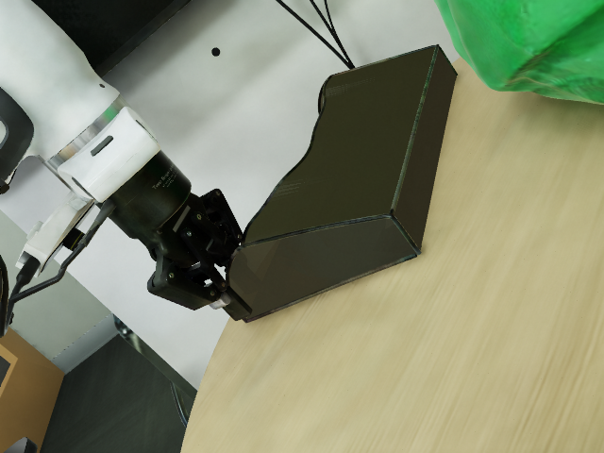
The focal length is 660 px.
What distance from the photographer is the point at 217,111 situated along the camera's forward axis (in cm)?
102.4

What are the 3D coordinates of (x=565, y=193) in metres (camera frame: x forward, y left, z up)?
(0.506, -0.203, 0.025)

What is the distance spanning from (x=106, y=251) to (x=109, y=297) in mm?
86

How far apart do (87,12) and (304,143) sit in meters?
0.380

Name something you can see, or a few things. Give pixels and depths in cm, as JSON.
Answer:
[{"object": "dark desk organizer", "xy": [381, 203], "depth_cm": 57.2}]

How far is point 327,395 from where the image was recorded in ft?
1.663

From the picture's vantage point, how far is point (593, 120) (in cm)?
55.7

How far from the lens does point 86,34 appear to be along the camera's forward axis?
0.864 metres

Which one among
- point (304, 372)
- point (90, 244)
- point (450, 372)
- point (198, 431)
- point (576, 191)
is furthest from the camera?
point (90, 244)

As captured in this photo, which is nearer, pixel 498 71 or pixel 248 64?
pixel 498 71

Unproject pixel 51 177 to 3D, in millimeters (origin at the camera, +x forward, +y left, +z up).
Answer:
(1026, 391, 76)

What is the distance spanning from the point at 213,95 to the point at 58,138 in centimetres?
51.6

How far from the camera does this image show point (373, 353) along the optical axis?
510 millimetres

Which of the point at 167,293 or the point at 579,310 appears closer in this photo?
the point at 579,310

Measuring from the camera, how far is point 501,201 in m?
0.553

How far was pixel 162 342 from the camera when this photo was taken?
1.164 m

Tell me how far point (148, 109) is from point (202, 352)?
0.447 m

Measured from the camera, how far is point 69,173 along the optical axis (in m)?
0.513
